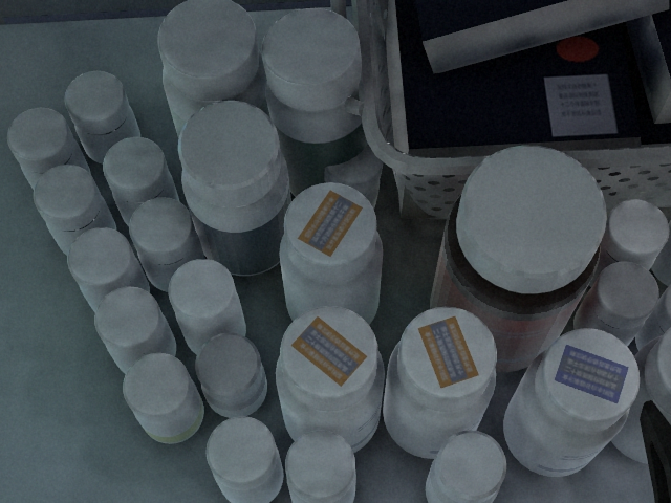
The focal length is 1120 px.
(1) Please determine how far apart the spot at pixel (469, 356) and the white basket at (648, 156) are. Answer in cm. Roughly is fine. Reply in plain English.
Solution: About 12 cm, straight-line.
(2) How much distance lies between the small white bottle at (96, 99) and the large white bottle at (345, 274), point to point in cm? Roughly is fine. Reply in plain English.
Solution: Around 16 cm.
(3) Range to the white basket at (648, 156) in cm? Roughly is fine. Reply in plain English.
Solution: Somewhere near 48 cm.
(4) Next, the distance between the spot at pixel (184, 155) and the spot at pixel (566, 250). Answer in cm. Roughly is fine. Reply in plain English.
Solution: Just about 16 cm.
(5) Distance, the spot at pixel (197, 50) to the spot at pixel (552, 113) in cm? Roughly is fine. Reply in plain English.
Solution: About 16 cm apart.
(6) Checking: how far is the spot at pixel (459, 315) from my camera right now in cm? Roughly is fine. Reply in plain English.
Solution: Looks like 45 cm.
